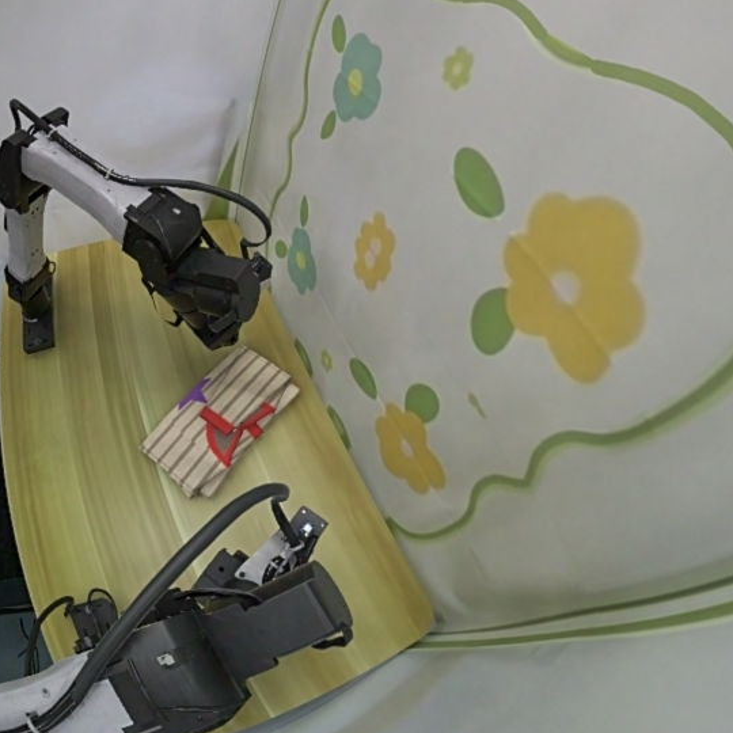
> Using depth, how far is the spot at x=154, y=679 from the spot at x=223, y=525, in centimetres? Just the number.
10.1
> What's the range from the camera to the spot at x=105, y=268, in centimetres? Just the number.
75.2
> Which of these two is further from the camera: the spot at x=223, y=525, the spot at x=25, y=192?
spot at x=25, y=192
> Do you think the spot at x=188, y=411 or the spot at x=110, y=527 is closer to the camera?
spot at x=110, y=527
